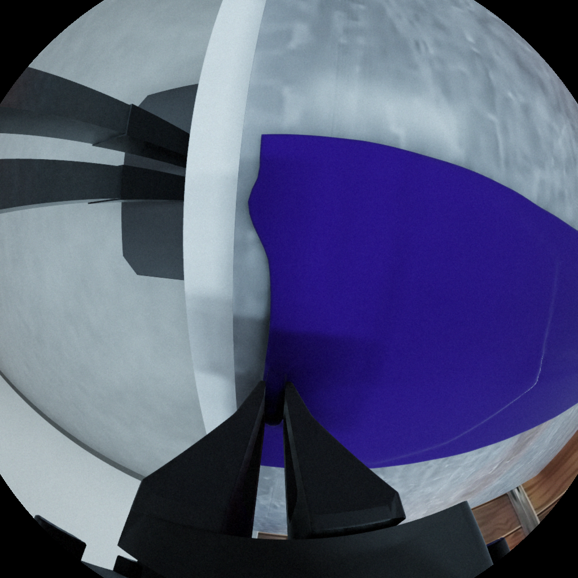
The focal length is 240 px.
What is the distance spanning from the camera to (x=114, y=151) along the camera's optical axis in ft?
2.50

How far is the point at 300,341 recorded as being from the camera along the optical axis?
0.10 metres

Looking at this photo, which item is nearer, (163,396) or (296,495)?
(296,495)

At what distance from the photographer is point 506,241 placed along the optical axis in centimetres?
8.3

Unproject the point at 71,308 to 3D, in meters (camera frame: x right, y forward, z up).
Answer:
(-1.409, 1.069, -0.126)

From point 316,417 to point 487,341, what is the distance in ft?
0.36

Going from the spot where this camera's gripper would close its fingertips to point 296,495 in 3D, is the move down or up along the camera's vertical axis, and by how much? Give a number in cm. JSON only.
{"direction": "down", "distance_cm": 3.1}

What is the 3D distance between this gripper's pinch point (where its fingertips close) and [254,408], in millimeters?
34

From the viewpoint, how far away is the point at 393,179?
3.26 inches

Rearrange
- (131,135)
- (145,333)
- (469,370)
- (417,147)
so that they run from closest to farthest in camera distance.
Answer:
(417,147) < (469,370) < (131,135) < (145,333)

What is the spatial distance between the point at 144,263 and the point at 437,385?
785 millimetres

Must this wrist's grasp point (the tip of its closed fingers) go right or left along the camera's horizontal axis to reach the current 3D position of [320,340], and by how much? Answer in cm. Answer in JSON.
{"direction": "right", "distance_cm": 2.1}

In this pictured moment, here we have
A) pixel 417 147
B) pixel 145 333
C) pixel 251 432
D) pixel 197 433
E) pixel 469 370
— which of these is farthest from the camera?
pixel 197 433

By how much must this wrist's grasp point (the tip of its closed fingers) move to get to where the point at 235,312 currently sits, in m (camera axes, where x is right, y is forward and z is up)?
(-0.020, 0.009, 0.037)

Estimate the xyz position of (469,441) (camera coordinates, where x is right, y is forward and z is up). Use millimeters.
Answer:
(159, 133, -134)

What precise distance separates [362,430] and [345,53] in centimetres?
20.7

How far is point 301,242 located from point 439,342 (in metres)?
0.09

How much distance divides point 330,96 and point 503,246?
0.362 ft

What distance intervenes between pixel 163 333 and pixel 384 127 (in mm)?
1194

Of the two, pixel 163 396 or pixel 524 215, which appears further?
pixel 163 396

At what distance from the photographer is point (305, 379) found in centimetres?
10.6

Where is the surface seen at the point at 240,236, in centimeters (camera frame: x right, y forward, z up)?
(-2.2, 10.2, 2.3)

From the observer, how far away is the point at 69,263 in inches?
38.09

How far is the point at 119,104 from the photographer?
18.6 cm

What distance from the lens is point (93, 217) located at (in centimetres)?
87.1

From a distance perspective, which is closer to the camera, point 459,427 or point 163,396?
point 459,427

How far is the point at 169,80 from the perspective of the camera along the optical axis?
2.135 feet
